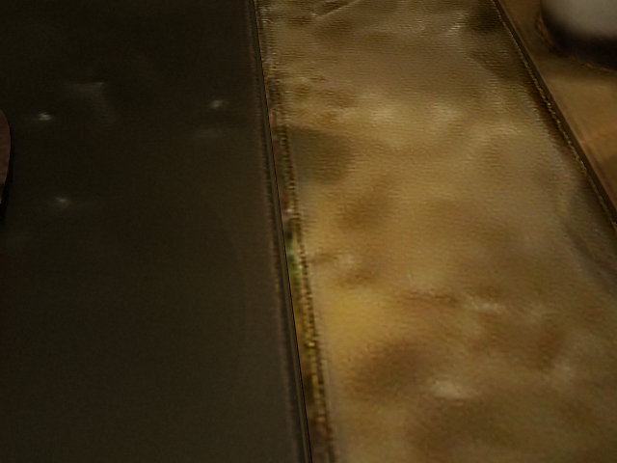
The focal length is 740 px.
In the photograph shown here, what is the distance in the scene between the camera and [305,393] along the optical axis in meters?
0.216

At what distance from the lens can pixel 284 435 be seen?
0.199 metres

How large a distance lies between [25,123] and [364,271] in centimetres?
15.3

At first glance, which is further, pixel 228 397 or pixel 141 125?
pixel 141 125

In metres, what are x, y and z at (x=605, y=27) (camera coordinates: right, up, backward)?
(0.128, 0.087, -0.317)

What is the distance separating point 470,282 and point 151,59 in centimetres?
18.0

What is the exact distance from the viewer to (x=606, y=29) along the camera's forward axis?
31.7cm

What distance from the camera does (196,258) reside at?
0.807 ft

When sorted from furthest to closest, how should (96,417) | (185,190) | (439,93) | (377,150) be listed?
(439,93) → (377,150) → (185,190) → (96,417)

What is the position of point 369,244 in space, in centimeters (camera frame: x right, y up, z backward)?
(2.2, -0.5, -26.0)

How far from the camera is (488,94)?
32.9 cm

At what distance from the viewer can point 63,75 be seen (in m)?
0.325

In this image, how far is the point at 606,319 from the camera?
23.7 centimetres

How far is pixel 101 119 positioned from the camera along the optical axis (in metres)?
0.302

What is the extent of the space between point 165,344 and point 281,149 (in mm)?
108

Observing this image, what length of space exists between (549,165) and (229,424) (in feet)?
0.552

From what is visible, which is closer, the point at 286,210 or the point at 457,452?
the point at 457,452

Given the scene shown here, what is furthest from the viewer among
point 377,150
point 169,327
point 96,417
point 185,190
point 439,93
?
point 439,93

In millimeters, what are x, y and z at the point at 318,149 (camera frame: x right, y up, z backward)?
(4, 33, -299)

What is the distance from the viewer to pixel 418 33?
367 mm

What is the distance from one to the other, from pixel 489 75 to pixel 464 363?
0.540 feet

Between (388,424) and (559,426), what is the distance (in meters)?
0.048

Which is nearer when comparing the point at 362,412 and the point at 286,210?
the point at 362,412
